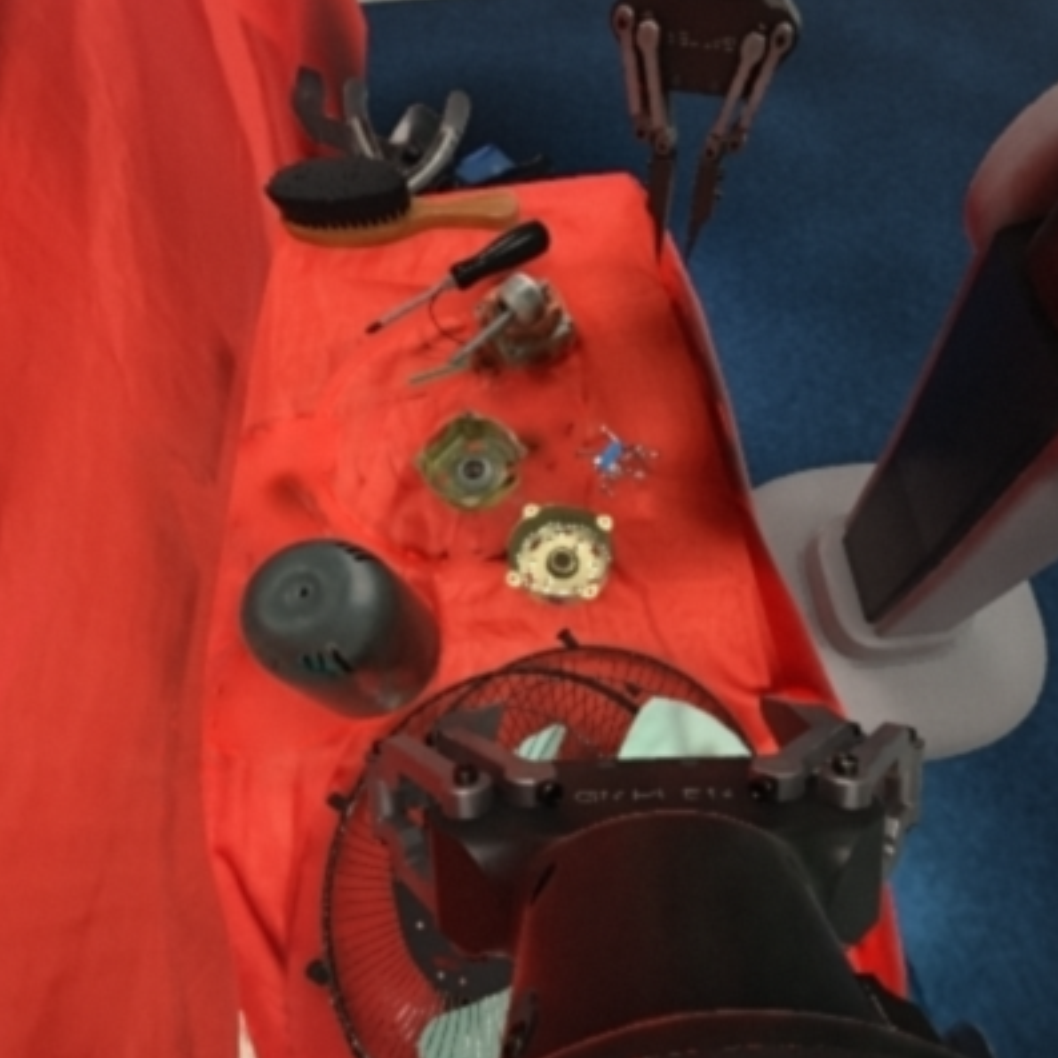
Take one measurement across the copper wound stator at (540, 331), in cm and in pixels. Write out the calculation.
Real size ≈ 7.0 cm
Endpoints: (506, 362), (565, 311)
Size in the image = √((565 - 506)² + (362 - 311)²) = 78 px
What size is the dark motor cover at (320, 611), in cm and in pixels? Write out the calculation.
Real size ≈ 14.2 cm
Endpoints: (266, 557), (412, 703)
Size in the image = √((412 - 266)² + (703 - 557)²) = 206 px
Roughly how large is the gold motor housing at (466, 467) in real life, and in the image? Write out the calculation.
Real size ≈ 8.8 cm
Endpoints: (437, 497), (508, 426)
Size in the image = √((508 - 437)² + (497 - 426)²) = 100 px
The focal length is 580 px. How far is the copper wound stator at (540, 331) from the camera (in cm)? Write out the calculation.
Distance = focal length × real size / size in the image = 580 × 7.0 / 78 = 52.1 cm
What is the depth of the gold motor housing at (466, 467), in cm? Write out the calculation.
Distance = focal length × real size / size in the image = 580 × 8.8 / 100 = 51.0 cm
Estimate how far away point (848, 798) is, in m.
0.113
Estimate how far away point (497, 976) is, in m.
0.303
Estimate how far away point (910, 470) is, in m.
0.670
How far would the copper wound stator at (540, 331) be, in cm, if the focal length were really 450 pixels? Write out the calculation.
Distance = focal length × real size / size in the image = 450 × 7.0 / 78 = 40.4 cm
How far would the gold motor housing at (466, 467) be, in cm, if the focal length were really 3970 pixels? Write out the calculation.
Distance = focal length × real size / size in the image = 3970 × 8.8 / 100 = 349.4 cm
